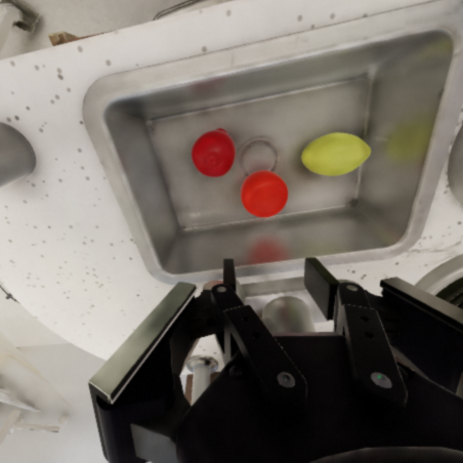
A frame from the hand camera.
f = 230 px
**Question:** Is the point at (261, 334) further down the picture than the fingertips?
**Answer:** Yes

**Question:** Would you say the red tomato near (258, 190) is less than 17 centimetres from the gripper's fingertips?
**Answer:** Yes

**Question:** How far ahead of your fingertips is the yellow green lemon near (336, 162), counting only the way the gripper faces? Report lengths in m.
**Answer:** About 0.062 metres

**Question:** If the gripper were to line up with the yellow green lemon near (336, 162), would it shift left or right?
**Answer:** Right

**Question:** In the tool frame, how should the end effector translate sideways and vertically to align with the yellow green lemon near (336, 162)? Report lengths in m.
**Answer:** 0.068 metres right, then 0.071 metres up

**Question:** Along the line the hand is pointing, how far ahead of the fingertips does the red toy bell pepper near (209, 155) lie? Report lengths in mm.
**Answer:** About 48 millimetres

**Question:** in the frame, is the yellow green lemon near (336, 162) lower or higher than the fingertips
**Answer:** Higher

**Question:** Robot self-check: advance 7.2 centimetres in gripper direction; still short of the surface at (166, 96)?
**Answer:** No

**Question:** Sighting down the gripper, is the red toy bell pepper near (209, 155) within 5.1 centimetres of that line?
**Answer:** No

